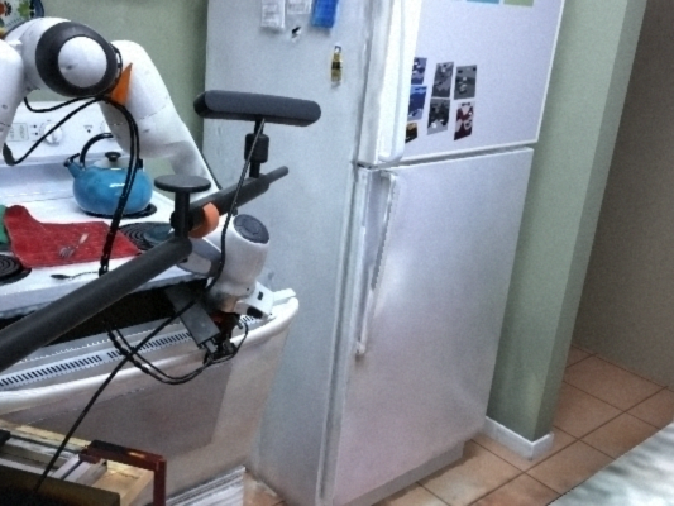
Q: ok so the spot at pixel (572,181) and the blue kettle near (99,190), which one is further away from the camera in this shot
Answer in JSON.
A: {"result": "spot at pixel (572,181)"}
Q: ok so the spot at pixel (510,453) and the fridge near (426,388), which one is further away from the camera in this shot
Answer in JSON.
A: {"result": "spot at pixel (510,453)"}
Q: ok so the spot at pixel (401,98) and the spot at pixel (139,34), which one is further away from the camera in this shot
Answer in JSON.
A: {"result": "spot at pixel (139,34)"}
